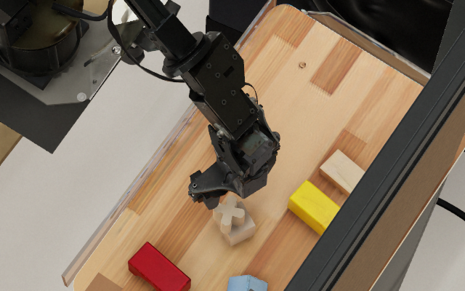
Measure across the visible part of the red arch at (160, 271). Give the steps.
Actual size ≈ 3.1 cm
Endpoints: (150, 284), (170, 261)
Size in pixels = √((170 − 150)² + (284 − 261)²) = 30 px
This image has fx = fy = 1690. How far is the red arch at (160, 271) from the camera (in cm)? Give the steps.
Depth = focal length × actual size / size in pixels = 1690 × 3.1 / 30 = 174.6 cm
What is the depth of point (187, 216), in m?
1.745
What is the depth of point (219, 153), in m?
1.541
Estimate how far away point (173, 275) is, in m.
1.690
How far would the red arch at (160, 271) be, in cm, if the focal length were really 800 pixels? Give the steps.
Depth = focal length × actual size / size in pixels = 800 × 3.1 / 30 = 82.7 cm
